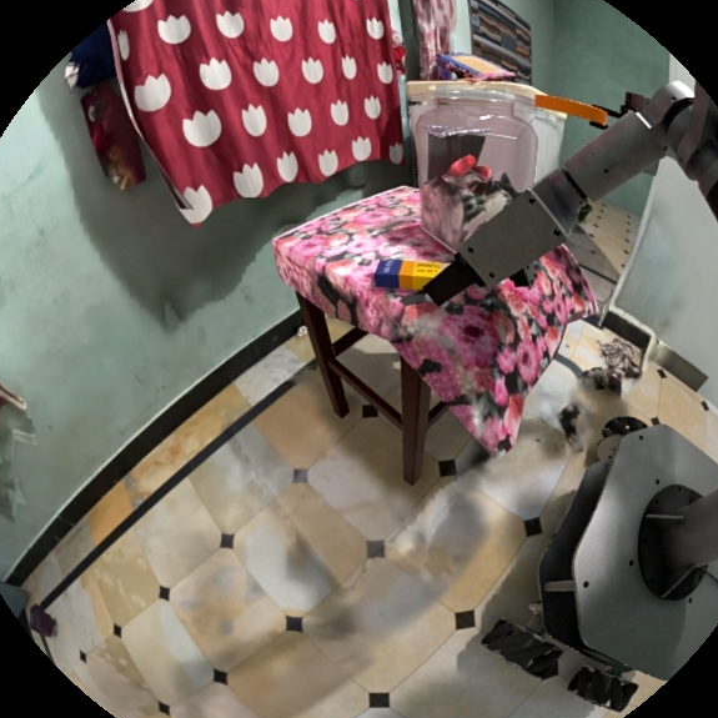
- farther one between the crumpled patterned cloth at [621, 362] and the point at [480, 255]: the crumpled patterned cloth at [621, 362]
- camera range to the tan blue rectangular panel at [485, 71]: 69.0cm
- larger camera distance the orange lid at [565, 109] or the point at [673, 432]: the point at [673, 432]
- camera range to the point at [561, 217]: 16.1cm
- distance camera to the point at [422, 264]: 35.0cm
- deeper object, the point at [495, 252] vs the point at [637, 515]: the point at [637, 515]
